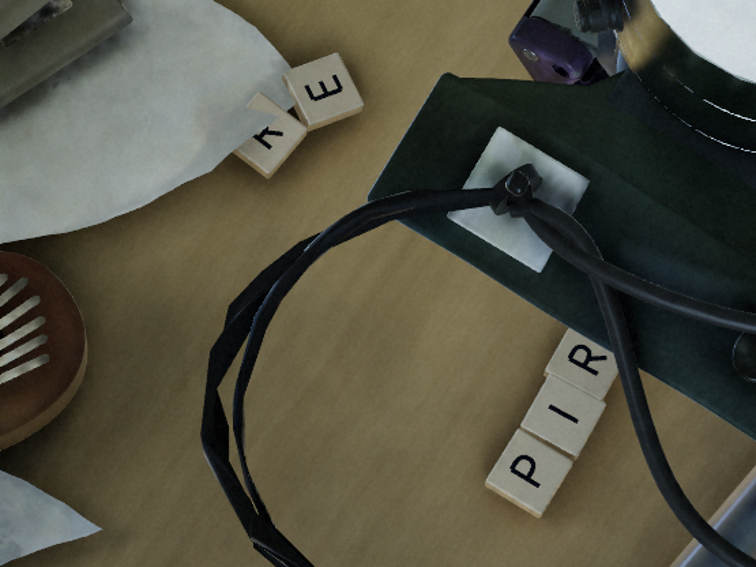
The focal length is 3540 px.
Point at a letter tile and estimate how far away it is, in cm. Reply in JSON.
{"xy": [523, 483], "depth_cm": 102.9}
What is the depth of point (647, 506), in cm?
103.5
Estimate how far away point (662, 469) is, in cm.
85.6
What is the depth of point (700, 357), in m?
0.862
